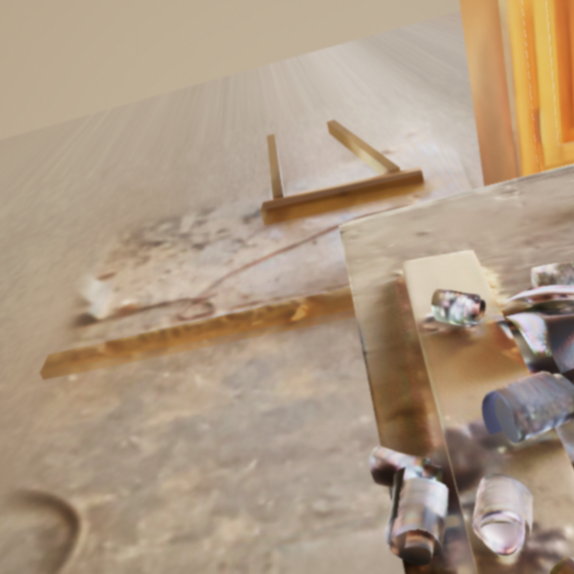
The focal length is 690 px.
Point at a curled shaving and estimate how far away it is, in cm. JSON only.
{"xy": [544, 401], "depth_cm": 27.0}
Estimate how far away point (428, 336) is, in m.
0.364
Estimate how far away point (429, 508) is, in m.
0.254
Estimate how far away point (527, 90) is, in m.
1.427
